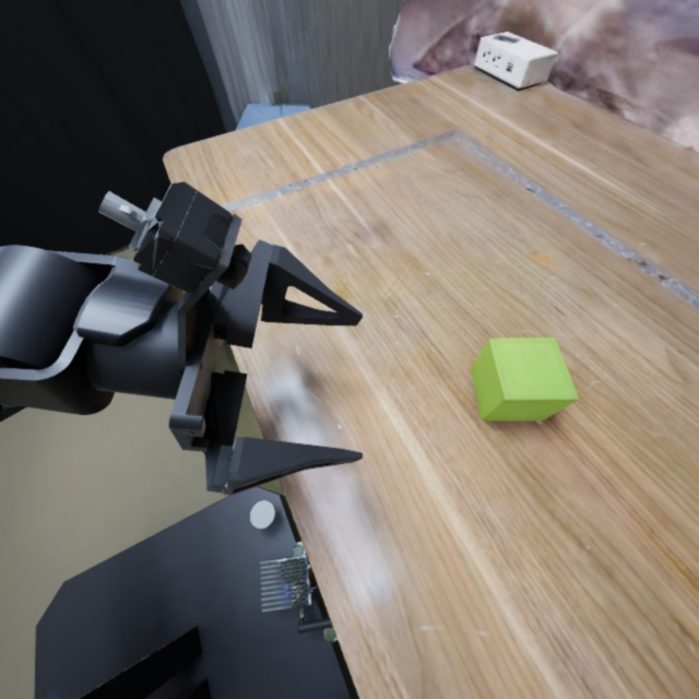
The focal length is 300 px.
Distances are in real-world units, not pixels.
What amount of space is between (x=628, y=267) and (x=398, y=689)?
18.16 inches

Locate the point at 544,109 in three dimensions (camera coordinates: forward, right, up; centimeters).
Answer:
(54.8, 35.3, 43.4)

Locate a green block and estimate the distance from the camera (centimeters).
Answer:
[513,369], 23.8 centimeters

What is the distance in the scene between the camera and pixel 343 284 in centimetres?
36.1

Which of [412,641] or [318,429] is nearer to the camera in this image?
[412,641]

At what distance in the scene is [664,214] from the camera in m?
0.398

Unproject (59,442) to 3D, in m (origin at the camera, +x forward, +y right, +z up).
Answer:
(1.166, -1.118, -0.360)

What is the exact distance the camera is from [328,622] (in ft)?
1.973

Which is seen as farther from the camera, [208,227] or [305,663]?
[305,663]

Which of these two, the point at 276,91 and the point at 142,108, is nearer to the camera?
the point at 142,108

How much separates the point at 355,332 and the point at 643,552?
11.28 inches

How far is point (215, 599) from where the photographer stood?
28.01 inches

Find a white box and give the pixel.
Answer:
(517, 61)

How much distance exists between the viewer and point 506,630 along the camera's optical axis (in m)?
0.203

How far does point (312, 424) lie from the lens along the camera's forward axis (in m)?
0.278

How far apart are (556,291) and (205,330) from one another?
36.5cm

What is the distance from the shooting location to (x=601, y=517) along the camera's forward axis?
0.763 feet

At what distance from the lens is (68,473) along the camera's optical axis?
1.108 metres

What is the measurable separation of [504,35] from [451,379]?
30.23 inches
